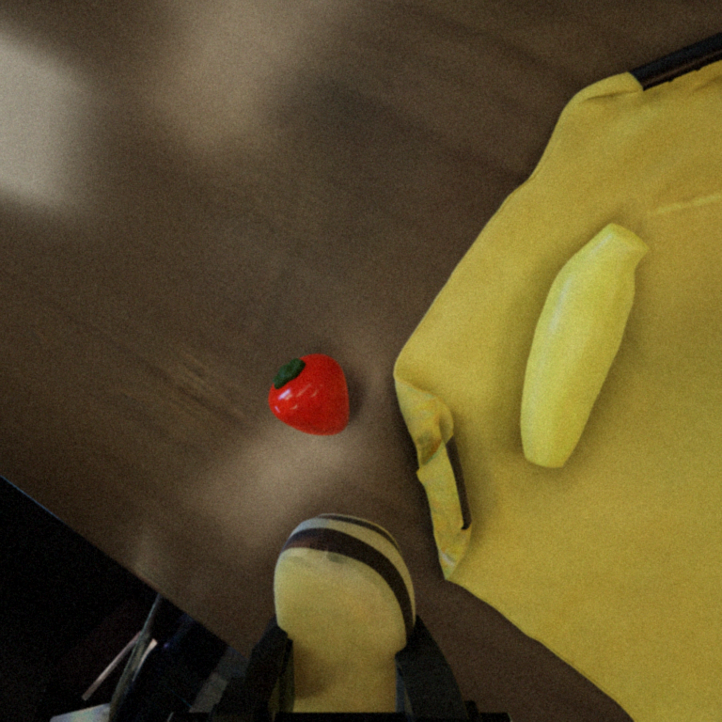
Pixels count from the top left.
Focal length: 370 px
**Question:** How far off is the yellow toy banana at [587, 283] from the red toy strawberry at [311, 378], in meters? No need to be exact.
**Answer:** around 0.12 m

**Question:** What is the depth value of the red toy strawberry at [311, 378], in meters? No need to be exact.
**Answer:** around 0.17 m

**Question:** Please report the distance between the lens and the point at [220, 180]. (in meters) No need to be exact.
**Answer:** around 0.20 m

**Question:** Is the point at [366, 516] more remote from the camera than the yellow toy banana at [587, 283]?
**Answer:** yes

